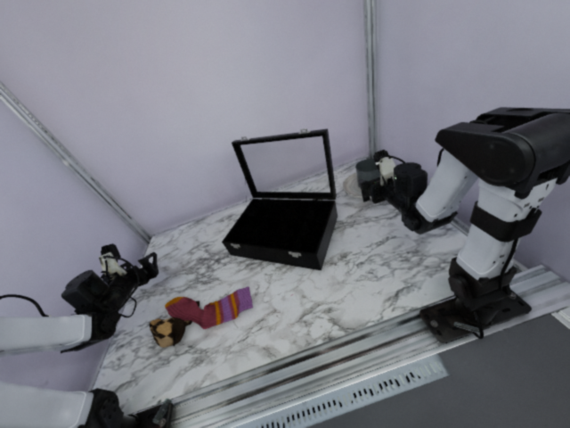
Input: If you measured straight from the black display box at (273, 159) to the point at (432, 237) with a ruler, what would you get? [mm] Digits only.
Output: 564
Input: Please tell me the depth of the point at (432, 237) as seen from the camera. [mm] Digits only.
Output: 648
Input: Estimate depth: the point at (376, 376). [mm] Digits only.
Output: 450
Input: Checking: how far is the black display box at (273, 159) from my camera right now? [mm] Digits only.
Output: 795
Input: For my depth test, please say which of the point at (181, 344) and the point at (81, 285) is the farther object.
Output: point at (181, 344)
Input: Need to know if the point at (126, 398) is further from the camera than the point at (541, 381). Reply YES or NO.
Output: YES
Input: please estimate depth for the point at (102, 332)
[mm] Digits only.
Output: 484
